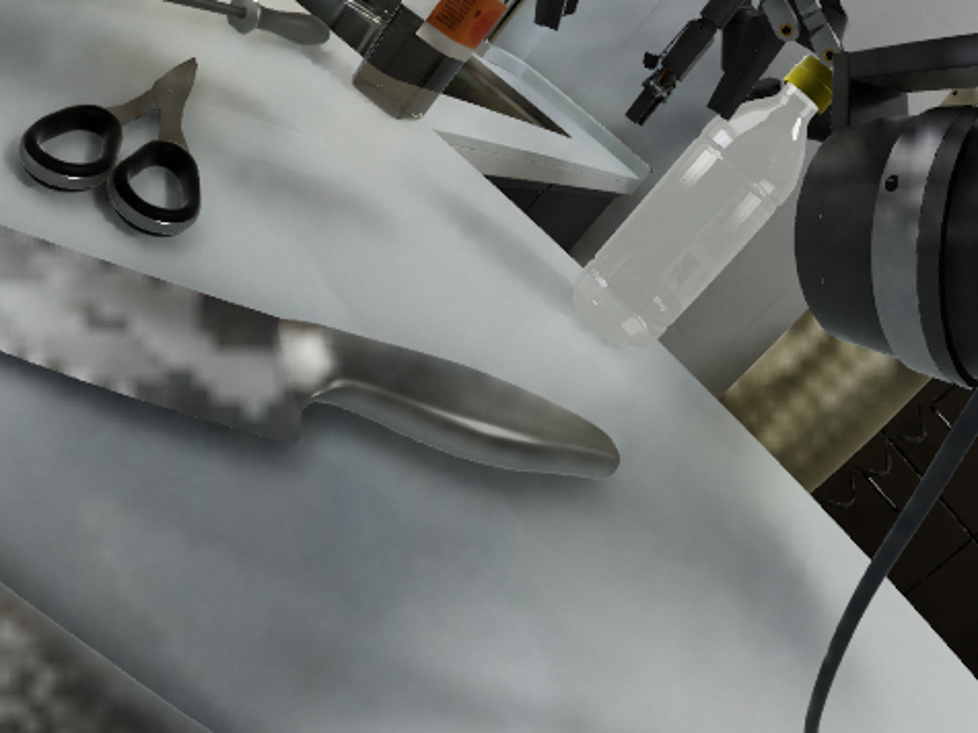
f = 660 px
The width of the translucent white bottle seen at x=715, y=192 is 6.2 cm.
